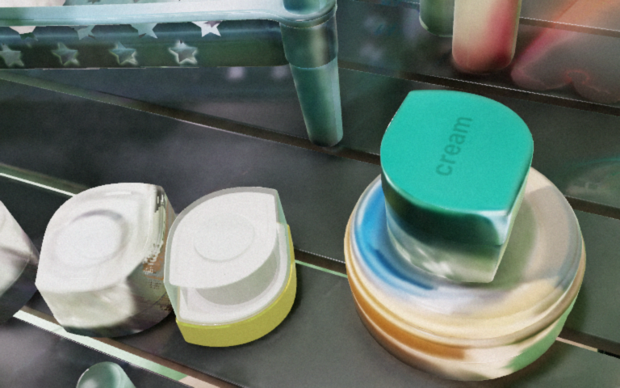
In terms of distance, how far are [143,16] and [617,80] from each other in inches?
9.18

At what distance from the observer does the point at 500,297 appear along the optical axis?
8.35 inches

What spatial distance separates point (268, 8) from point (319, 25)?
0.022 meters

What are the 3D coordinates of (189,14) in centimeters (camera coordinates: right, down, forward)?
(-4.9, -7.3, 27.0)

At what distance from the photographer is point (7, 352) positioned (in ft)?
0.872

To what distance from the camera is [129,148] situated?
0.339 metres

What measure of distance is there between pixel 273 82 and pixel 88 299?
0.548 feet

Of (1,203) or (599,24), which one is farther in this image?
(599,24)

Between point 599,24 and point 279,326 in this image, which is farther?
point 599,24

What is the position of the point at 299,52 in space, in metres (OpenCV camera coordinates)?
(-0.004, -0.058, 0.269)

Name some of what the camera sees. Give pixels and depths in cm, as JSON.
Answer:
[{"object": "yellow container", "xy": [280, 306], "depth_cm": 25.4}, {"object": "teal lid jar", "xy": [444, 252], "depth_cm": 20.7}, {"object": "round tub", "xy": [450, 332], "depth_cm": 21.4}]

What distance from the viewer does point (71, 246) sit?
0.257 m

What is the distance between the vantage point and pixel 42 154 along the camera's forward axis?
0.343m

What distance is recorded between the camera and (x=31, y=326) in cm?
27.3

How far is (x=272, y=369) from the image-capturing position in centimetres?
24.8

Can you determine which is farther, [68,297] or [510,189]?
[68,297]

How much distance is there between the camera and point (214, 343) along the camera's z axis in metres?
0.253

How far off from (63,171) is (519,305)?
0.760 ft
